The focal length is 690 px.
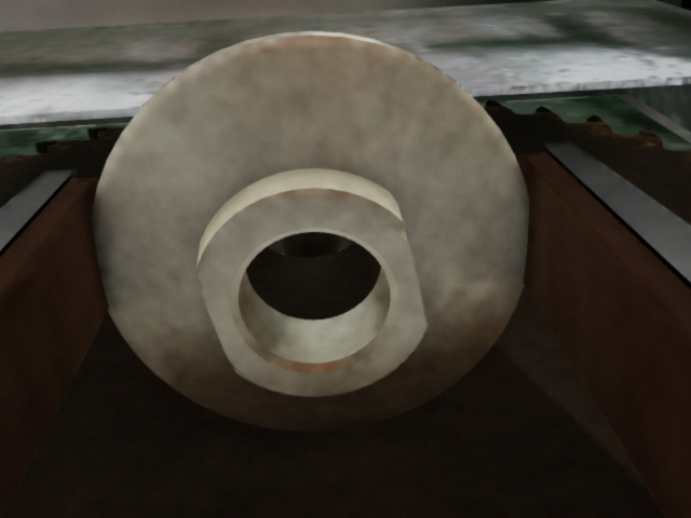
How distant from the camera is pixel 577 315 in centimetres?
6.7

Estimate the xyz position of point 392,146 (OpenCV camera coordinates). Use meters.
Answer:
(0.005, -0.012, 0.073)

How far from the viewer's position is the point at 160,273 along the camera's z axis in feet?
0.26

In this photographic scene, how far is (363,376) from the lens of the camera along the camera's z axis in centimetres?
7.8

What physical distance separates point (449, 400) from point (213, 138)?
0.204 feet

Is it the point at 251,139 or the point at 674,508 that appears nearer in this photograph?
the point at 674,508

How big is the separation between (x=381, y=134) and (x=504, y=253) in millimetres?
21

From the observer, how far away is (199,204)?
0.07 meters

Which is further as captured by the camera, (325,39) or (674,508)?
(325,39)

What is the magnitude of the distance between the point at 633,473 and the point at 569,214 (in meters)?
0.05

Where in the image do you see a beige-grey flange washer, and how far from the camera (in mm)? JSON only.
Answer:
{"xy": [176, 271], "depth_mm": 77}

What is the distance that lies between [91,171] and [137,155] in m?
0.15

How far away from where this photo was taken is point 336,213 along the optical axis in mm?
69

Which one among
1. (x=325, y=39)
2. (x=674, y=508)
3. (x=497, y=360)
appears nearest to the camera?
(x=674, y=508)

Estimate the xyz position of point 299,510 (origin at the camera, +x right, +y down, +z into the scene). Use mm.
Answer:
(-6, 34, 93)

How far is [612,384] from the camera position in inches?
2.35

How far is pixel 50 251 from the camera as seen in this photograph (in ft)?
0.21

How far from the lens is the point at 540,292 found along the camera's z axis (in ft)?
0.26
